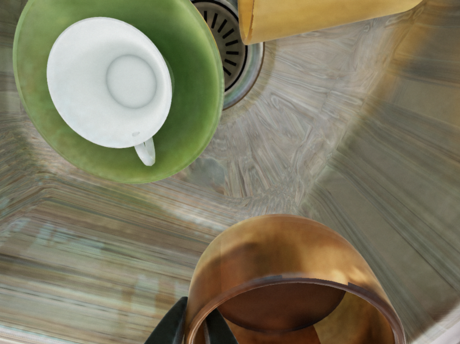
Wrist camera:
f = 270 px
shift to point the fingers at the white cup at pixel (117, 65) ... Left: 7.7 centimeters, then up: 15.7 centimeters
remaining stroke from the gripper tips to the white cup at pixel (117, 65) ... 13.6 centimeters
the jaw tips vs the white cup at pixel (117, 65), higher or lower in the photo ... Lower
